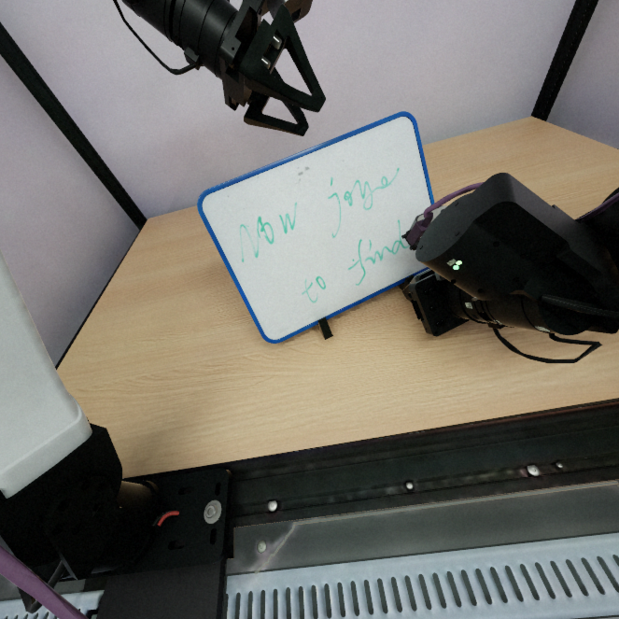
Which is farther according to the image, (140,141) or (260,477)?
(140,141)

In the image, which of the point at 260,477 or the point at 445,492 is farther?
the point at 260,477

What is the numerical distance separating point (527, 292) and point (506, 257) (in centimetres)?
2.9

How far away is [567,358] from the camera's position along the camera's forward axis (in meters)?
0.293

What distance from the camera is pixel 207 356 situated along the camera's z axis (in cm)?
39.1

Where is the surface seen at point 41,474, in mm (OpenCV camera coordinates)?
(-163, 100, 152)

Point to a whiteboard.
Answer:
(316, 247)

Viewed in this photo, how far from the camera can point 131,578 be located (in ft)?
0.749

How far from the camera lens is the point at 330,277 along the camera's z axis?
1.161 ft

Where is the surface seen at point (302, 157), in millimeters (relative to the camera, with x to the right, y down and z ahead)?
(-9, -184, 307)

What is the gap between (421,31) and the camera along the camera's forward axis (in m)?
0.570

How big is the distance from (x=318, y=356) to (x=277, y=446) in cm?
12.1

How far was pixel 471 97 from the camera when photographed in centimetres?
67.7

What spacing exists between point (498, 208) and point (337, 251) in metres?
0.208

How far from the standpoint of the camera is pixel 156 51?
1.768ft

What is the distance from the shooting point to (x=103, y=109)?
0.599 m

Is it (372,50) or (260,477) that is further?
(372,50)

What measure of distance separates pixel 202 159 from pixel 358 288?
0.635 metres
